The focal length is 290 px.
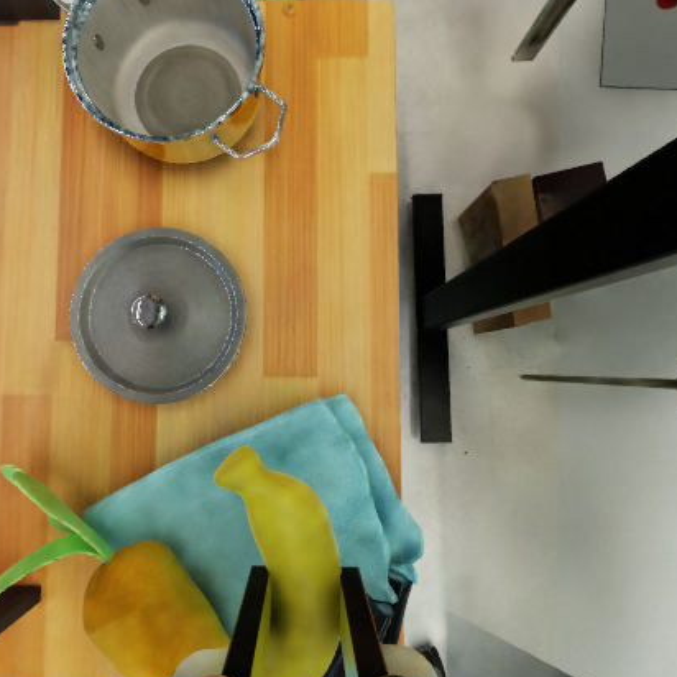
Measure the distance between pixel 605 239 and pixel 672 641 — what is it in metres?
1.097

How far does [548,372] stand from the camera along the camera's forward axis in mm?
790

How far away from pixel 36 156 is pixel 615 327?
108.4 centimetres

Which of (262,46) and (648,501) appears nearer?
(262,46)

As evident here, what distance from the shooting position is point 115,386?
0.469 feet

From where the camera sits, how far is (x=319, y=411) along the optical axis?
13.7cm

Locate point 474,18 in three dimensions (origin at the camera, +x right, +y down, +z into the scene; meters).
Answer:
(0.334, -0.828, 0.859)

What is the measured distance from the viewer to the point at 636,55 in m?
0.889

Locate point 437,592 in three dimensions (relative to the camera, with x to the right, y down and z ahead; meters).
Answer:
(0.231, 0.630, 0.707)

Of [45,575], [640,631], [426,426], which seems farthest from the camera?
[640,631]

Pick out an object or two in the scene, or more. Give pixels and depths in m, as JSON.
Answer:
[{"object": "gray metal container", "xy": [186, 79], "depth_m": 0.167}, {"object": "yellow banana", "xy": [290, 546], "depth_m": 0.084}, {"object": "metal lid", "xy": [161, 344], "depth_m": 0.148}, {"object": "orange carrot", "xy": [120, 617], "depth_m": 0.095}]

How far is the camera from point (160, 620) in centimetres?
10.3

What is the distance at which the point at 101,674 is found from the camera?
0.429 feet

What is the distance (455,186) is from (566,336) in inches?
18.49

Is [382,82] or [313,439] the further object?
[382,82]

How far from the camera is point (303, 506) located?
0.089 m

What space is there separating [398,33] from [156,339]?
42.40 inches

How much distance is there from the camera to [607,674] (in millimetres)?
733
